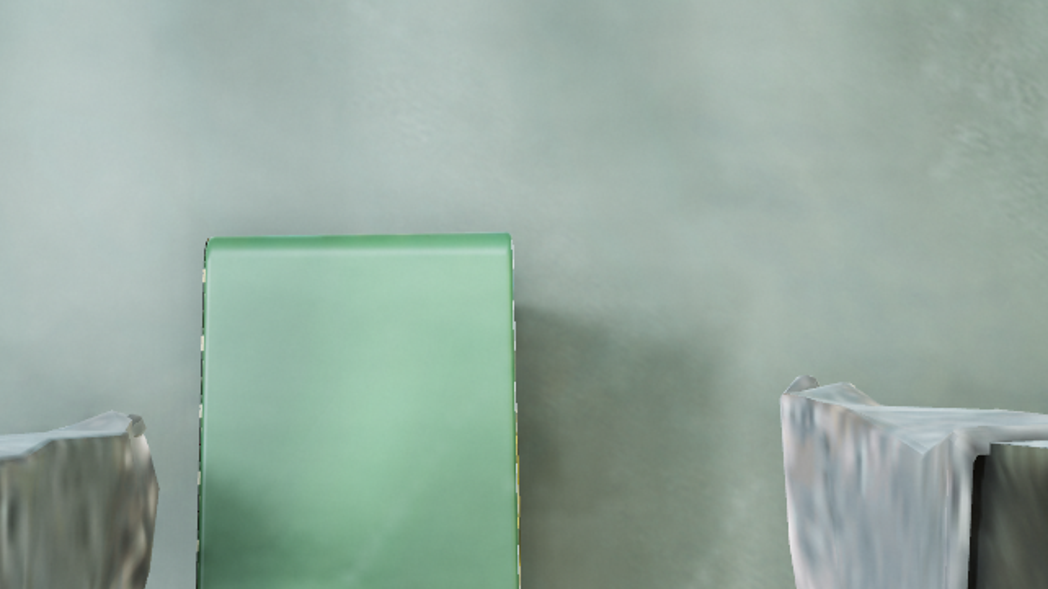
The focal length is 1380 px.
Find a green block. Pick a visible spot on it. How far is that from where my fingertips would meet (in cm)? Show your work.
Where the fingertips would meet: at (466, 444), depth ≈ 9.9 cm
Green block: at (386, 358), depth ≈ 9.2 cm
Ahead = object depth - fingertip depth = 9.2 - 9.9 = -0.7 cm
Right of the fingertips ≈ -0.5 cm
Down from the fingertips ≈ -0.7 cm
Straight-line distance = √(ahead² + right² + down²) = √((-0.7)² + (-0.5)² + (-0.7)²) = 1.1 cm
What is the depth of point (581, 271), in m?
0.13
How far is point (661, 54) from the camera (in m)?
0.14
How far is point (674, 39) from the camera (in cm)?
13.6
